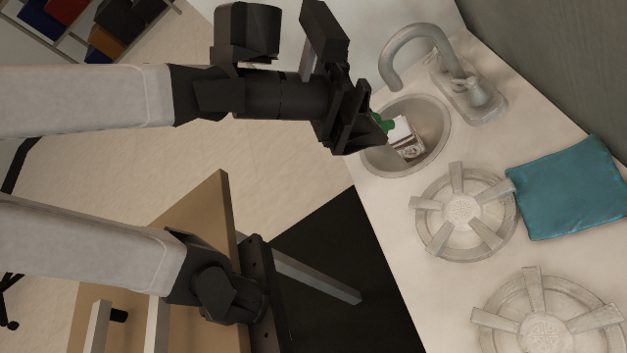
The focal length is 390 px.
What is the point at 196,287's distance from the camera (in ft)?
1.311

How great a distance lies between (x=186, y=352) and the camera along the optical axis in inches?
19.48

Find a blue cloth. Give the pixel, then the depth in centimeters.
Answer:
(552, 197), 44.5 centimeters

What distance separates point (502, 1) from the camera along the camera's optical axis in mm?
447

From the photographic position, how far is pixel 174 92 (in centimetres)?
35.1

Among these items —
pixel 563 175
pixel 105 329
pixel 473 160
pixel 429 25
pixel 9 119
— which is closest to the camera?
pixel 9 119

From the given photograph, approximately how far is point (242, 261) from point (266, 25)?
31.9 centimetres

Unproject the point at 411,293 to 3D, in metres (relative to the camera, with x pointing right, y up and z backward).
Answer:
(0.127, -0.151, -0.500)

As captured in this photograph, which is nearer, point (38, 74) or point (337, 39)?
point (38, 74)

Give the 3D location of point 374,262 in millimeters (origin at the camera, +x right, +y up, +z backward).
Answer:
(176, -246, -1113)

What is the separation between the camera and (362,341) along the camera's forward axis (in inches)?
40.35

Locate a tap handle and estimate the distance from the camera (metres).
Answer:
[479,101], 0.539 metres

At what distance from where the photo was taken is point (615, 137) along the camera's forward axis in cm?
40.5

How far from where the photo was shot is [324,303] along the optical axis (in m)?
1.149

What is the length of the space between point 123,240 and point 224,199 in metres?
0.252

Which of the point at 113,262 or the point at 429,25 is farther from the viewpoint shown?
the point at 429,25

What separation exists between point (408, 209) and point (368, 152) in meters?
0.147

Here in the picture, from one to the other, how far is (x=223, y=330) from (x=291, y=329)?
29.76 inches

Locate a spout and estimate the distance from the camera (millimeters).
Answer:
(391, 83), 542 millimeters

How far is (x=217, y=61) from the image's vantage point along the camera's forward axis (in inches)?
16.22
